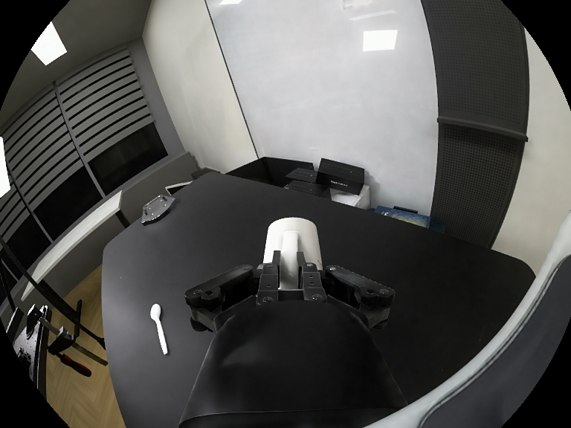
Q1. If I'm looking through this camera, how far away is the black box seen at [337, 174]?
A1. Approx. 32.8 inches

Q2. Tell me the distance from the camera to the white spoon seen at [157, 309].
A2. Approx. 14.4 inches

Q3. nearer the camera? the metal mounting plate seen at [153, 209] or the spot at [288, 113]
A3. The metal mounting plate seen at [153, 209]

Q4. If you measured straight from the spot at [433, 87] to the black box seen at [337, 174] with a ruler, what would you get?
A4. Approx. 20.3 inches

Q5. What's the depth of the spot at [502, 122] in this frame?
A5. Approx. 13.1 inches

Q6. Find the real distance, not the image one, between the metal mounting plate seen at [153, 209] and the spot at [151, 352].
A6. Approx. 27.5 inches

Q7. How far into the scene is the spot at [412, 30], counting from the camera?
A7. Approx. 14.8 inches

